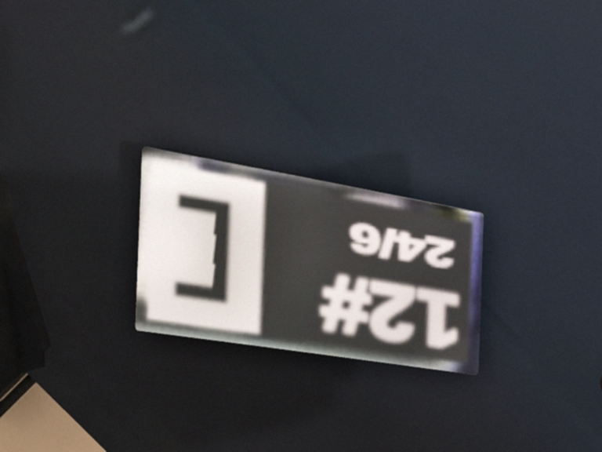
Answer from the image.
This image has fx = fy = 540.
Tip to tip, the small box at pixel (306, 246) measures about 5.8 centimetres.
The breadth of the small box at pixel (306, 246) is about 2.9 centimetres.
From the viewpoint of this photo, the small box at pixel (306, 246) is 9.1 centimetres away.
